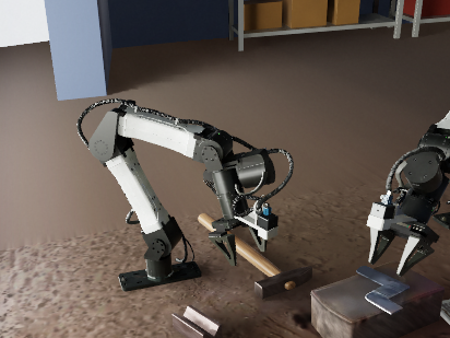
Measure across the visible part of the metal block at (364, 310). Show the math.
True size ~ 25.6 cm
Opposite edges: (316, 329), (437, 284)
Apparent size = sqrt((437 - 316)**2 + (329 - 284)**2) = 129 px
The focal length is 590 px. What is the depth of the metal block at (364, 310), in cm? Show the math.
Distance = focal length * true size / apparent size = 590 * 25.6 / 129 = 117.1 cm
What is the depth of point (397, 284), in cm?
118.8
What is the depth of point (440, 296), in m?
1.178
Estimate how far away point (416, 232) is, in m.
1.124
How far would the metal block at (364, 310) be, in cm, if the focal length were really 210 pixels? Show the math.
Distance = focal length * true size / apparent size = 210 * 25.6 / 129 = 41.7 cm
